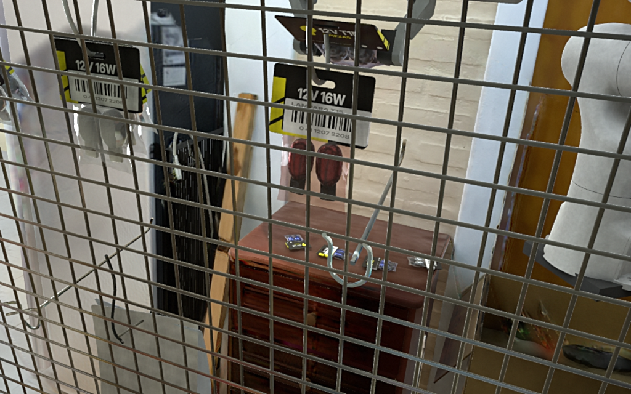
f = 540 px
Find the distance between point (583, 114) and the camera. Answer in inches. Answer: 33.4 inches
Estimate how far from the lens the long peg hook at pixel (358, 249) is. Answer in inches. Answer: 13.4 inches
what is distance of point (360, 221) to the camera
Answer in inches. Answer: 60.3 inches
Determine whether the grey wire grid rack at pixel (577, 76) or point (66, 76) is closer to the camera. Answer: The grey wire grid rack at pixel (577, 76)
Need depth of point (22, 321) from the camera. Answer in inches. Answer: 18.7 inches
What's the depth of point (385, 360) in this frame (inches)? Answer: 48.6 inches
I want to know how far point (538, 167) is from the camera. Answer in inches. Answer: 54.3 inches
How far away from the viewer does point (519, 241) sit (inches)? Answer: 57.3 inches
